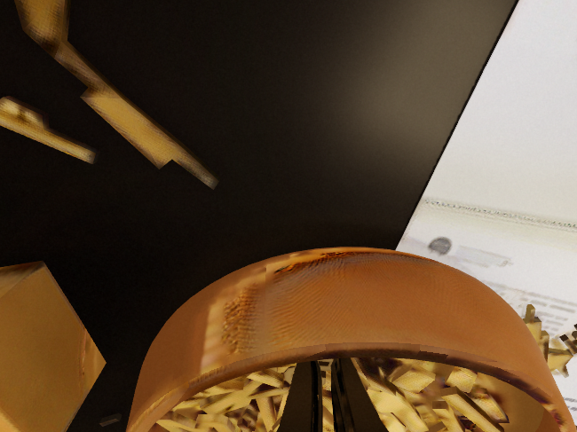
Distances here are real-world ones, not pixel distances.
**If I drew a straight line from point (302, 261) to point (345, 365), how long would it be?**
Around 3.6 cm

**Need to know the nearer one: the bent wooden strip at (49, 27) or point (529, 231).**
The bent wooden strip at (49, 27)

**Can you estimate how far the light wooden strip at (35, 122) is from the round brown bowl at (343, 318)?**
Around 10.0 cm

